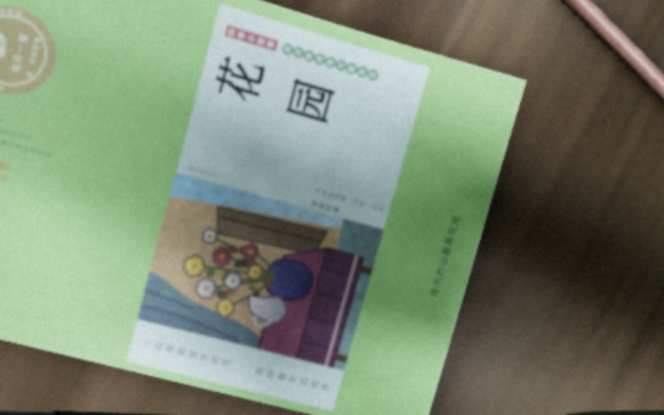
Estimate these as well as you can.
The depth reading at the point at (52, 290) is 197 mm.
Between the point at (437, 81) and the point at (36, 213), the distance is 175 mm.
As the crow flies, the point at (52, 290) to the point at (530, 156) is 219 mm.
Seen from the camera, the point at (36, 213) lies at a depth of 195 mm.
